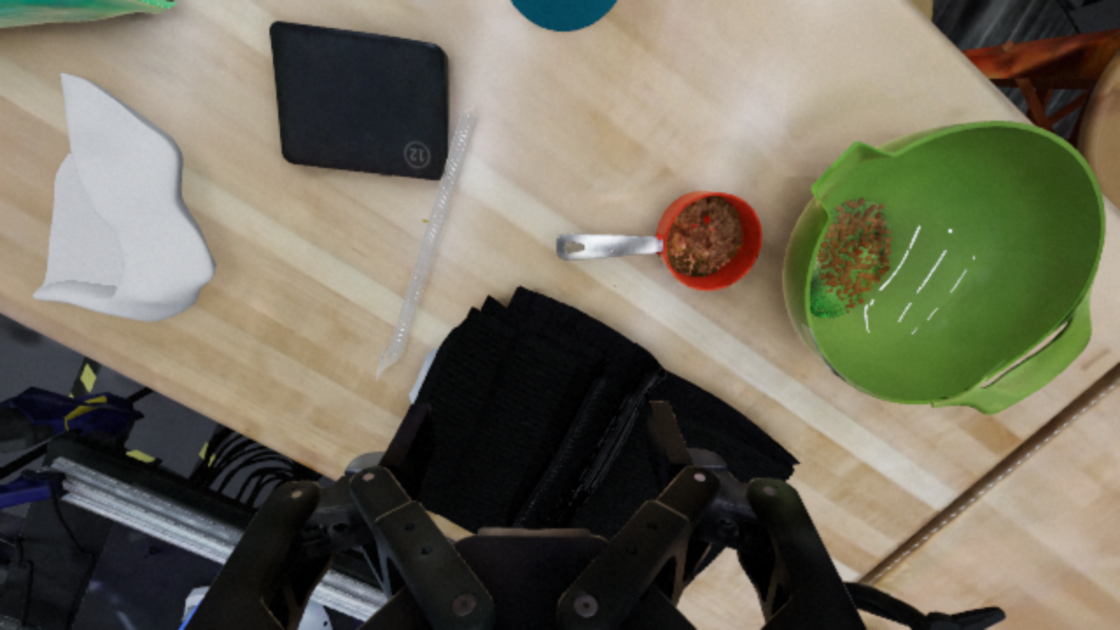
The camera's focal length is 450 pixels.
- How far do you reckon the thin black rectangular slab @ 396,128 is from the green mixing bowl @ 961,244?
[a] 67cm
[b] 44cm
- b
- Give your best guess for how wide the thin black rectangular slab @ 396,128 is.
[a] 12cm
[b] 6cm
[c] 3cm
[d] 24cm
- a
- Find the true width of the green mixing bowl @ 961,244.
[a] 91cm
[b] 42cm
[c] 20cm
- c
